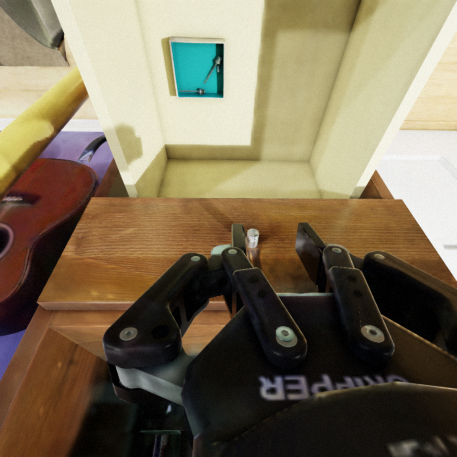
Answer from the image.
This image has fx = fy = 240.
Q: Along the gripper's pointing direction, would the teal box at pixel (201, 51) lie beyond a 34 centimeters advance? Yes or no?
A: no
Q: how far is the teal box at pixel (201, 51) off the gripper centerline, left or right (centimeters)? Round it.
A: 6 centimeters to the left
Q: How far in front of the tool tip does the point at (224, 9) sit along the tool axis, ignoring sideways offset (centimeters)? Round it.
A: ~24 centimeters
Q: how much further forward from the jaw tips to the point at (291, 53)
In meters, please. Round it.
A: ~0.25 meters
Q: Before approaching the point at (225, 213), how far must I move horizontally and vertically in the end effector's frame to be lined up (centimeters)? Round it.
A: 3 centimeters to the left, 2 centimeters down
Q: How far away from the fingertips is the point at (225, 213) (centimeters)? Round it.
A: ~10 centimeters
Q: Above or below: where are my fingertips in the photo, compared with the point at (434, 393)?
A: above
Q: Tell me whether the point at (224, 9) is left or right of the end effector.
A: left
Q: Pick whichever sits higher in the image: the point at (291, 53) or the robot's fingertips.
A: the point at (291, 53)
